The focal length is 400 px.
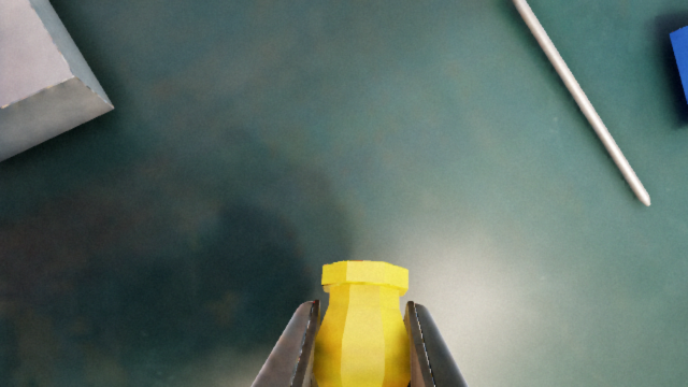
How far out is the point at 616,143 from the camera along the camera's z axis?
0.17m

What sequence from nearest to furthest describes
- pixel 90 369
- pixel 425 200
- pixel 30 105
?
pixel 30 105 < pixel 90 369 < pixel 425 200

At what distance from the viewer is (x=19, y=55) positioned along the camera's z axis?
93 mm

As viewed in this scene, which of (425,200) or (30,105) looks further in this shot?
(425,200)

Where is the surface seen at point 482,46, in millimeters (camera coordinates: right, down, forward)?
(55, -58, 158)

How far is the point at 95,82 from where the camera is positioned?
118mm

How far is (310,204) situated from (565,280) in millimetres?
108

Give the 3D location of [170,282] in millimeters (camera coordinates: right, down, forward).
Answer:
(-55, 28, 126)

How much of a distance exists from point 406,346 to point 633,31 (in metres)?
0.18

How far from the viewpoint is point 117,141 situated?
125mm

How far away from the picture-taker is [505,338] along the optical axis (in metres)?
0.15

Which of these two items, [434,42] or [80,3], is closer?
[80,3]

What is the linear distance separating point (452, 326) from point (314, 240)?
0.06m

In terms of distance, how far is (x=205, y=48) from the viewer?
0.13 metres

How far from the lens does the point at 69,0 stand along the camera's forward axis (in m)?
0.12

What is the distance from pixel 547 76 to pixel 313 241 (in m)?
0.12

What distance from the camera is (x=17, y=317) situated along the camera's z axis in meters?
0.12

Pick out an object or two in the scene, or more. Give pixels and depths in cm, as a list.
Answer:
- thin pointed rod (639, 186): 16.7 cm
